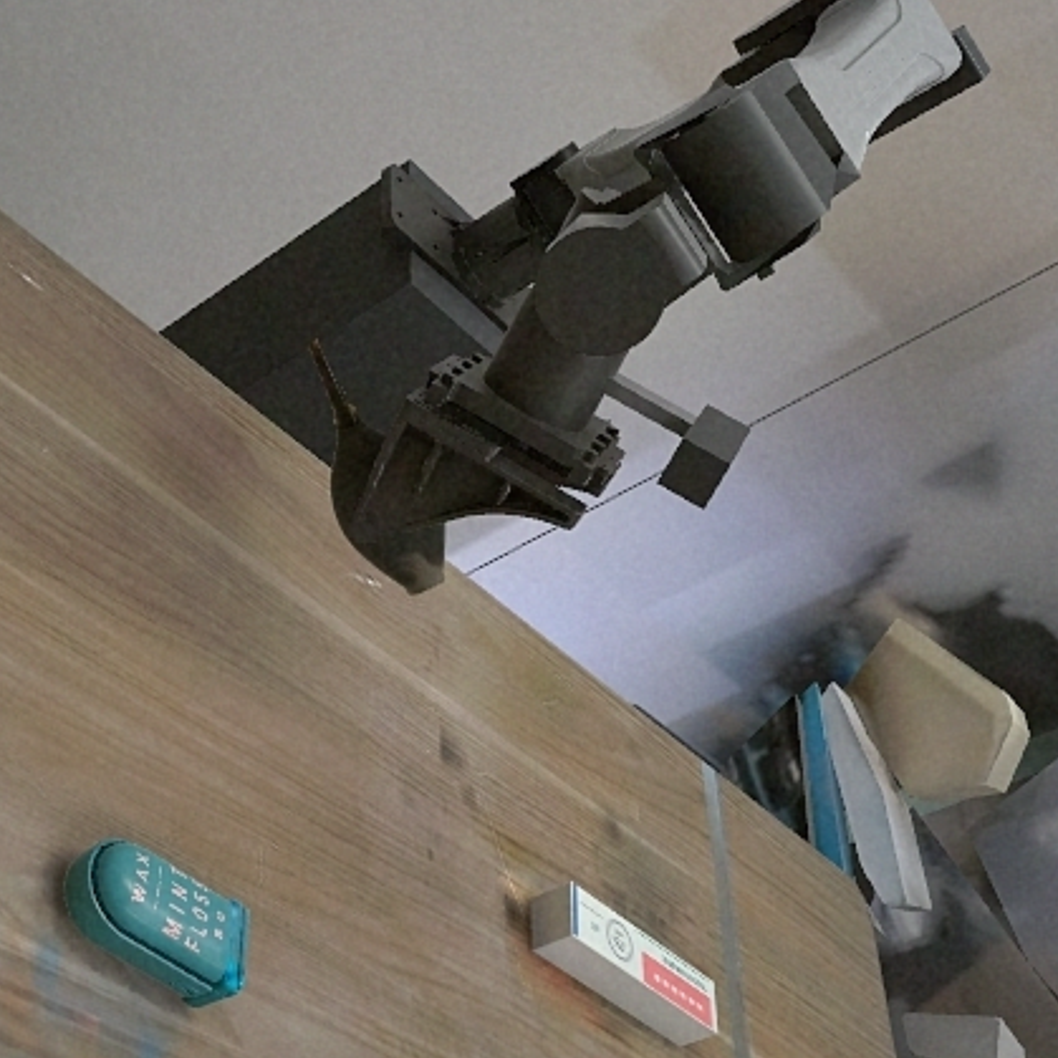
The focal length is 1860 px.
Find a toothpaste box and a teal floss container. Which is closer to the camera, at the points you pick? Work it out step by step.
Toothpaste box: at (599, 963), depth ≈ 105.5 cm
Teal floss container: at (102, 895), depth ≈ 77.9 cm
Compare the depths: 77.9 < 105.5
Closer: teal floss container
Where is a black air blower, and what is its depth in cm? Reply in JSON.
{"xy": [349, 488], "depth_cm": 93.4}
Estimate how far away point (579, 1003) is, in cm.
106.3
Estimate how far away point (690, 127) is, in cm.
85.4
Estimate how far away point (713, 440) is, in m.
0.874
